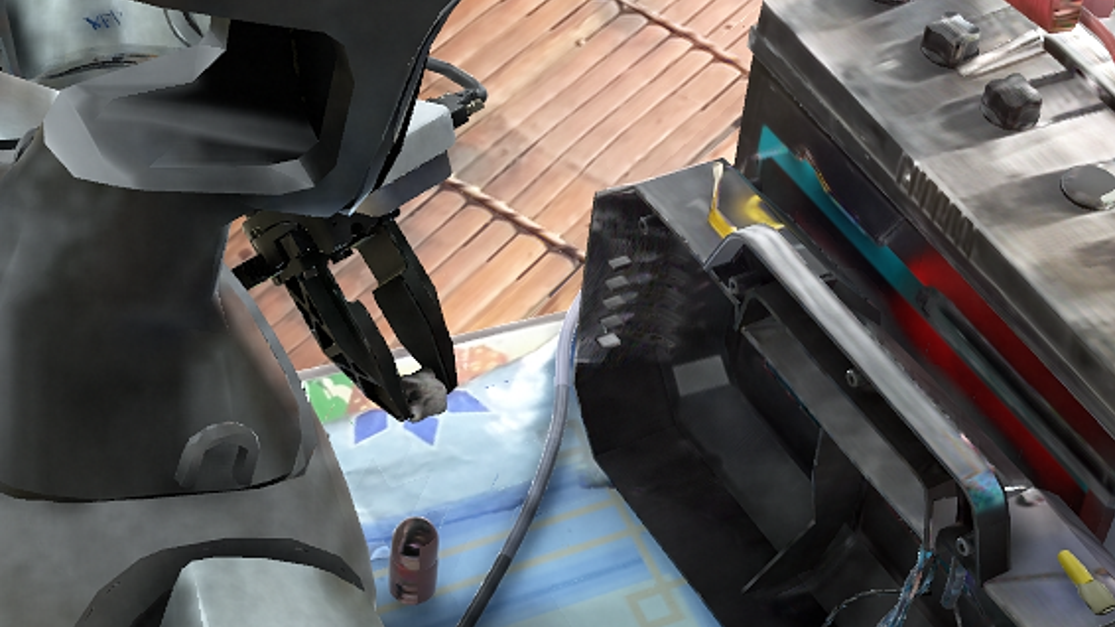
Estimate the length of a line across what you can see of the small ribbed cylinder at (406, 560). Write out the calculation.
Physical size ~ 2.2 cm
Opposite edges: (388, 560), (439, 560)
Size in the image = 439 - 388 = 51 px
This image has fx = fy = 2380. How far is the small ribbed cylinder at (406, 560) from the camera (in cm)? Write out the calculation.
Depth = focal length * physical size / size in the image = 2380 * 2.2 / 51 = 102.7 cm
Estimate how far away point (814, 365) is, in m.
0.91
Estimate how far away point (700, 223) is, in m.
0.94
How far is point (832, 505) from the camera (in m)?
1.01
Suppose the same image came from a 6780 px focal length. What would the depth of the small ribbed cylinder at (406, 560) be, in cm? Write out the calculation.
Depth = focal length * physical size / size in the image = 6780 * 2.2 / 51 = 292.5 cm
